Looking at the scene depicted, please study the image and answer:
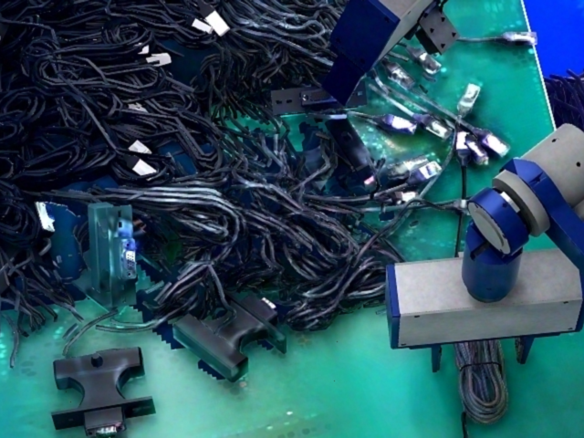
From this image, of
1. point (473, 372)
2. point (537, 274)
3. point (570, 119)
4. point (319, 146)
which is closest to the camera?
point (537, 274)

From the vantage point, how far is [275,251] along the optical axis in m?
2.297

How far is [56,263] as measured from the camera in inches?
90.48

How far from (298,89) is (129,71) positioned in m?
0.152

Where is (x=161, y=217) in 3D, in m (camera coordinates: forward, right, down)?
(2.305, -0.113, -0.001)

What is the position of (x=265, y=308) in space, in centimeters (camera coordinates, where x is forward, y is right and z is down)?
(227.3, -2.3, 7.6)

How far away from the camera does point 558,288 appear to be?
207.2cm

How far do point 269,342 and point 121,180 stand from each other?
0.193m

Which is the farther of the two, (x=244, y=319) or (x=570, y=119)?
(x=570, y=119)

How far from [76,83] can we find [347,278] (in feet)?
1.006

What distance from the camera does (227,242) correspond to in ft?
7.434

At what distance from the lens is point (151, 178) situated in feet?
7.559

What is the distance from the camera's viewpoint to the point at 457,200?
2357 millimetres

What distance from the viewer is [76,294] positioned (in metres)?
2.313

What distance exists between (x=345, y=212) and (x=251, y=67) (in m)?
0.177

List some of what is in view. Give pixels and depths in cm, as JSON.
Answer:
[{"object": "black cable", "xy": [466, 155], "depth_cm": 239.3}]

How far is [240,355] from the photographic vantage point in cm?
223.3
